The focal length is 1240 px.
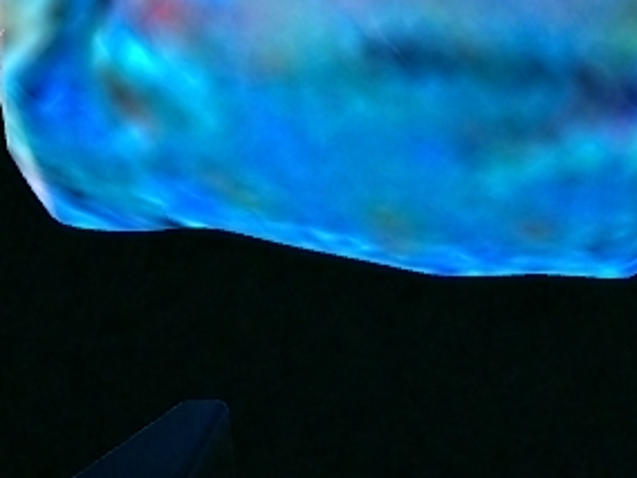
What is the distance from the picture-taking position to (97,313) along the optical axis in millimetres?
198

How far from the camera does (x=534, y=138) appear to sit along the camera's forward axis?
0.13 meters

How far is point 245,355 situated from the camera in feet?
0.65

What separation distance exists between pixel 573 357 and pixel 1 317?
8.9 centimetres

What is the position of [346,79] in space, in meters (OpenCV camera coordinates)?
(0.003, -0.017, 0.132)

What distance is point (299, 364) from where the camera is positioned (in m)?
0.20

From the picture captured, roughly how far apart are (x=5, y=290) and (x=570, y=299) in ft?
0.28

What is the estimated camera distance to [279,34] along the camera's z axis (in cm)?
13.3

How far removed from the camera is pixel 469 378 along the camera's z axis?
0.20m

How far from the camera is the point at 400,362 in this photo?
0.20 m

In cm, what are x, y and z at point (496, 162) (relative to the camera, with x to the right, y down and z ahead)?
(1.9, -0.8, 13.3)

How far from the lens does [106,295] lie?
0.645ft

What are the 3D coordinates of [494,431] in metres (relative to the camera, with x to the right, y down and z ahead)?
(0.029, 0.031, 0.202)

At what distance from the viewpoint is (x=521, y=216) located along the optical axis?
14.2 cm
